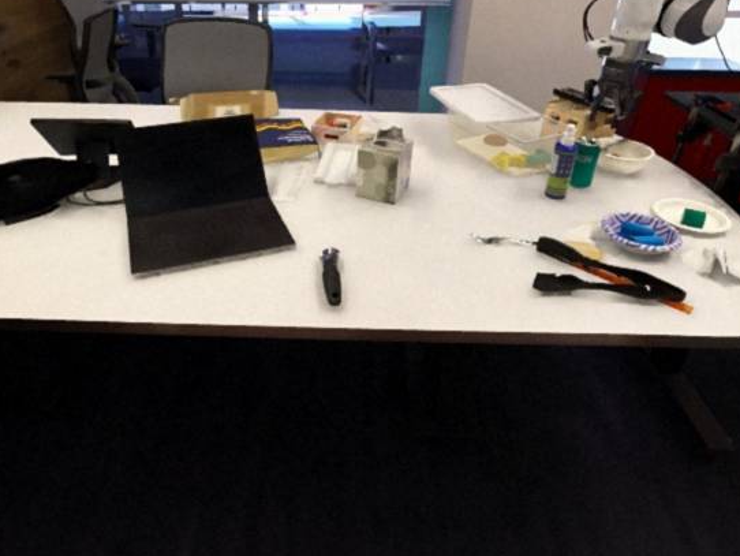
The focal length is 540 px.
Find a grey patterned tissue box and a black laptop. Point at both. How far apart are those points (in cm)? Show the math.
Grey patterned tissue box: at (393, 152), depth ~ 129.4 cm
Black laptop: at (194, 201), depth ~ 130.7 cm
Difference in the image plane ~ 49.4 cm
Depth difference = 130.7 - 129.4 = 1.3 cm
Straight-line distance = sqrt(difference in the image plane**2 + depth difference**2) = sqrt(49.4**2 + 1.3**2) = 49.4 cm
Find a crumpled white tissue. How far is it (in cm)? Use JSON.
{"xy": [705, 256], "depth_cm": 111.5}
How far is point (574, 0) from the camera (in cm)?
265.3
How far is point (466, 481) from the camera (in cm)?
149.1
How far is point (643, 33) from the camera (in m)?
1.257
